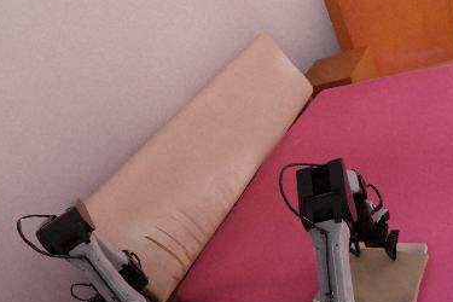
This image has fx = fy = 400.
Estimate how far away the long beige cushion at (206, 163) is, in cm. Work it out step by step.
True span ~ 44.1 cm
Edges: (166, 122), (239, 197)
Span in the image = sqrt((239 - 166)**2 + (197 - 122)**2) = 105 px
Depth = focal length * true span / span in the image = 400 * 44.1 / 105 = 168.0 cm
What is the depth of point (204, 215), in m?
1.593
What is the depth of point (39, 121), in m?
1.307
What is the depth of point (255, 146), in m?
1.884
